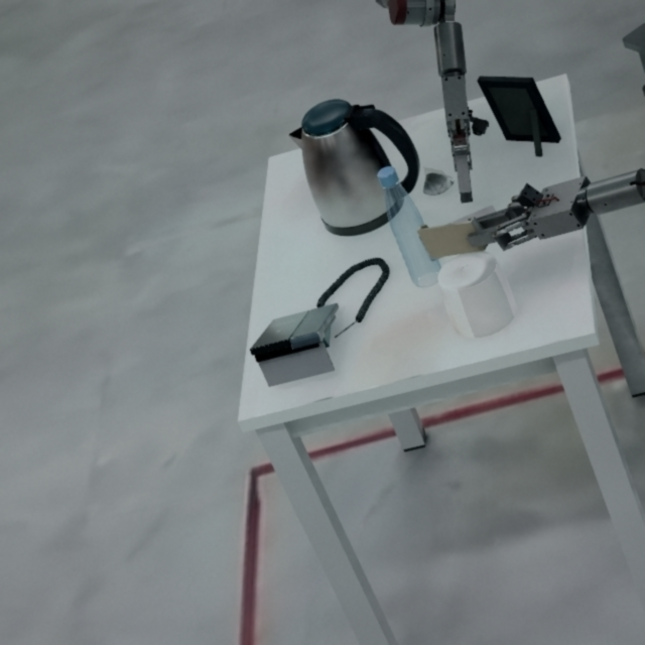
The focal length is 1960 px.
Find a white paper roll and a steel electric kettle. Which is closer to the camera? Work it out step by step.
White paper roll: pixel (468, 281), depth ≈ 313.3 cm
Steel electric kettle: pixel (350, 208), depth ≈ 350.1 cm
Depths: 313.3 < 350.1
Closer to the camera: white paper roll
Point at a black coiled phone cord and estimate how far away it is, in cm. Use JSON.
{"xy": [356, 266], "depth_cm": 344.5}
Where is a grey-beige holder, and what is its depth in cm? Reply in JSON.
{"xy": [452, 237], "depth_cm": 311.8}
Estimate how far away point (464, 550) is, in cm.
395.2
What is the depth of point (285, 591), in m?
4.04
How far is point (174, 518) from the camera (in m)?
4.35
